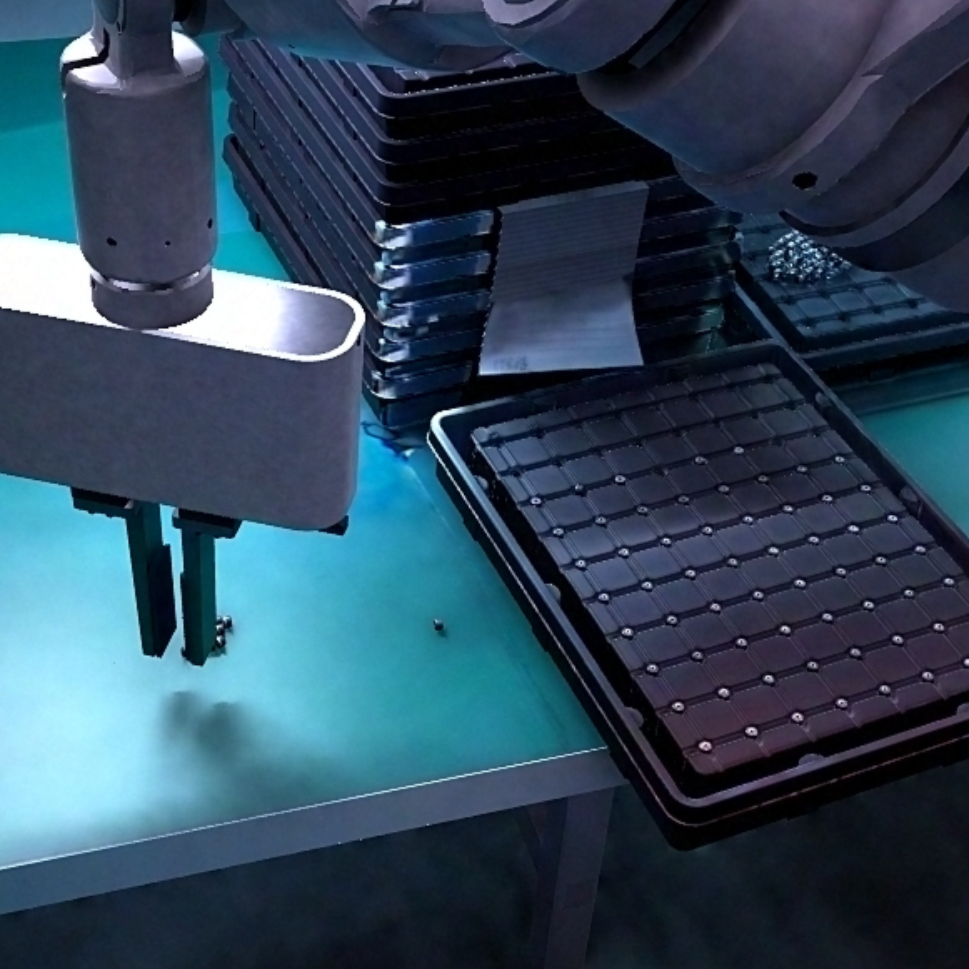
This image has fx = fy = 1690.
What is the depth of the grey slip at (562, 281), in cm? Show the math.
Real span ≈ 9.7 cm
Edges: (560, 370), (565, 193)
Span in the image = √((565 − 560)² + (370 − 193)²) = 177 px
Depth = focal length × real span ÷ span in the image = 1690 × 9.7 ÷ 177 = 92.6 cm
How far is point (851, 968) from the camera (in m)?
1.521
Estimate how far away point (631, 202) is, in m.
0.901
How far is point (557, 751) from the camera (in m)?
0.774
